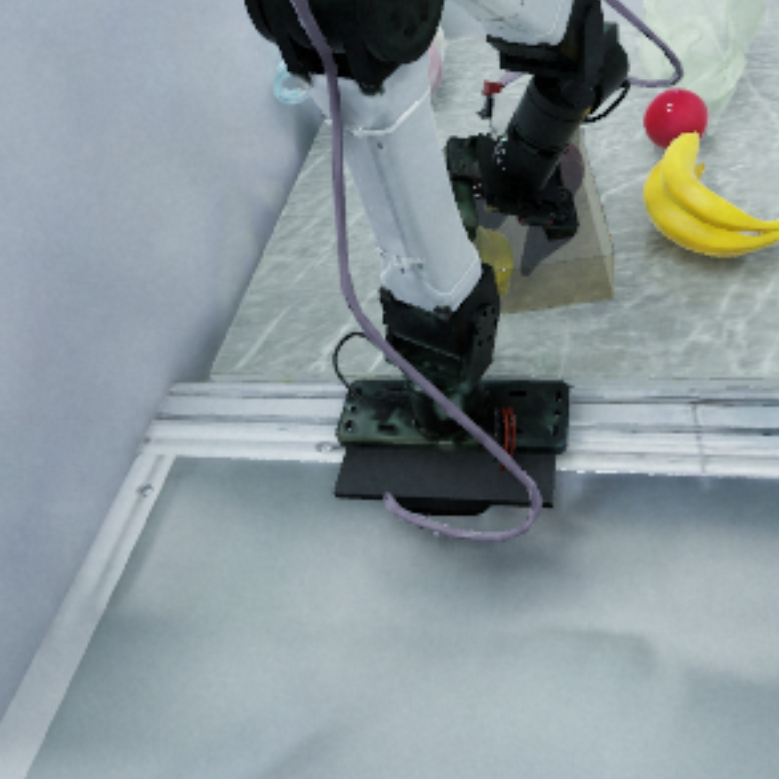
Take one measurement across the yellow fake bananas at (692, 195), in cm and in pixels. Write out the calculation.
True size ≈ 13.0 cm
Endpoints: (658, 162), (751, 252)
Size in pixels = √((751 - 658)² + (252 - 162)²) = 129 px
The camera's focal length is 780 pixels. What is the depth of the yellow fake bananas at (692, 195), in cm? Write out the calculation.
Depth = focal length · true size / size in pixels = 780 · 13.0 / 129 = 78.6 cm
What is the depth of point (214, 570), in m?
0.627
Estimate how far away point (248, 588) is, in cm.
61.0
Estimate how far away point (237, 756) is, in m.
0.522
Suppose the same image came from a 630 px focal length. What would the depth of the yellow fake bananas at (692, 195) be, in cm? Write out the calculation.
Depth = focal length · true size / size in pixels = 630 · 13.0 / 129 = 63.5 cm
